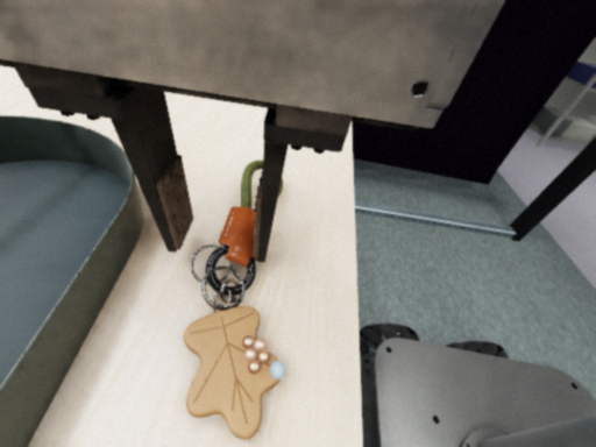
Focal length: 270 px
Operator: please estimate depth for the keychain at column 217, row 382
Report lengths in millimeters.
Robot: about 111 millimetres
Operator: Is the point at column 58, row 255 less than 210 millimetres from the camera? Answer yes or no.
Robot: yes
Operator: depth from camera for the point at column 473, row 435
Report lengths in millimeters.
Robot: about 494 millimetres
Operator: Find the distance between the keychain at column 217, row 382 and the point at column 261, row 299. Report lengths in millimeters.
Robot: about 45 millimetres
